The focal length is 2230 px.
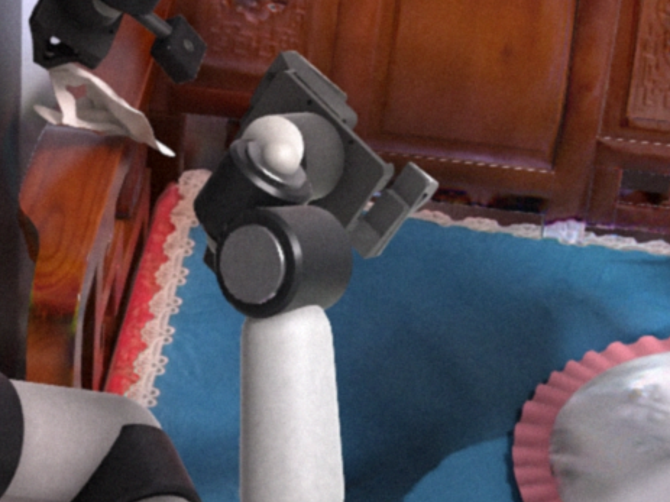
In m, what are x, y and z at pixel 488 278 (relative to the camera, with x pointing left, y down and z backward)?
(-0.161, 0.029, -2.343)

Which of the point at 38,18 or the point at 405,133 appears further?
the point at 405,133

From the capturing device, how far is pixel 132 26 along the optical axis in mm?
2242

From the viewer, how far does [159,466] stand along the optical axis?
147.8 cm

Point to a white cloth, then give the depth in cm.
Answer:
(91, 110), 202.8 cm

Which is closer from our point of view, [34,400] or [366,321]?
[34,400]

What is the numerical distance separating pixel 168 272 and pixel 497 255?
0.355 meters

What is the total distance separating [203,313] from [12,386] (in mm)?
817

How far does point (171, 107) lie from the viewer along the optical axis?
2377mm

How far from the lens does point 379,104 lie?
237.1 centimetres

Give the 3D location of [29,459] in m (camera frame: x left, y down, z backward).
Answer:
(0.196, 0.134, -1.434)

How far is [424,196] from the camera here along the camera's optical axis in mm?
1501

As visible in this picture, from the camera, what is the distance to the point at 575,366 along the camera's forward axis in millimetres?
2200

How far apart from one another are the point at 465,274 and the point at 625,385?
0.879 feet

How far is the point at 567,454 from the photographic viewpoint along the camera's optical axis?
6.774ft

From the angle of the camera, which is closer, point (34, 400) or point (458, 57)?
point (34, 400)

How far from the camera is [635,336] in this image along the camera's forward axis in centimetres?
228.6

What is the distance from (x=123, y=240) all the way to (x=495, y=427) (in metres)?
0.413
